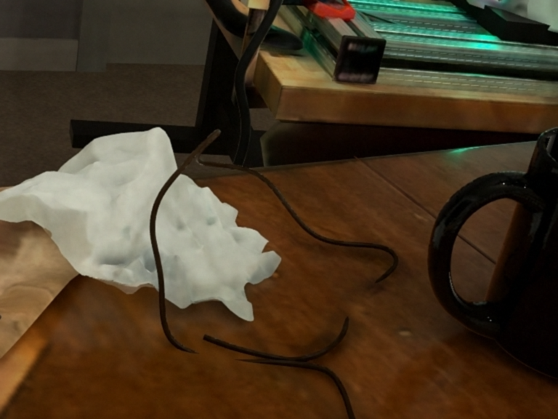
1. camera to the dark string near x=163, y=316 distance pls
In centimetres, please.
~42.1 centimeters
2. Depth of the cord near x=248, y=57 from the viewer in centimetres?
~80.6 centimeters
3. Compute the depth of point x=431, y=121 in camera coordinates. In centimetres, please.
~84.0 centimeters
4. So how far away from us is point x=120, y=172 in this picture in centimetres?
~46.1 centimeters
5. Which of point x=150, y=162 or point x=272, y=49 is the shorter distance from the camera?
point x=150, y=162
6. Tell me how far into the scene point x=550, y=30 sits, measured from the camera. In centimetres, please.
~88.1 centimeters
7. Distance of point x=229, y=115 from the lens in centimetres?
~196.6 centimeters
